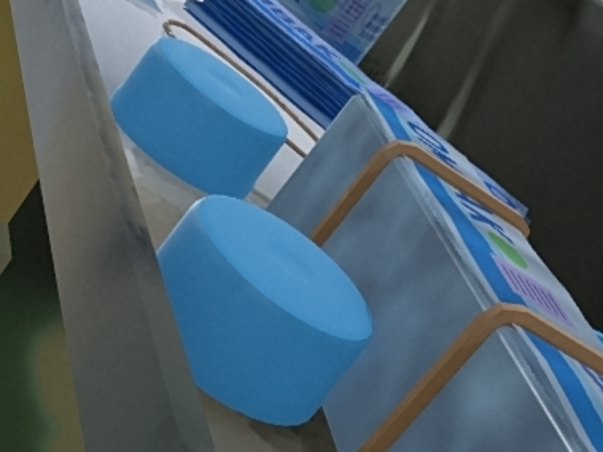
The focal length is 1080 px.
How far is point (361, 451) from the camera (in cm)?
14.7
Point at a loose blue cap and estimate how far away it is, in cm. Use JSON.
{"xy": [279, 312], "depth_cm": 14.2}
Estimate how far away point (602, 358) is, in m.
0.147
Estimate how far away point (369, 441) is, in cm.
14.6
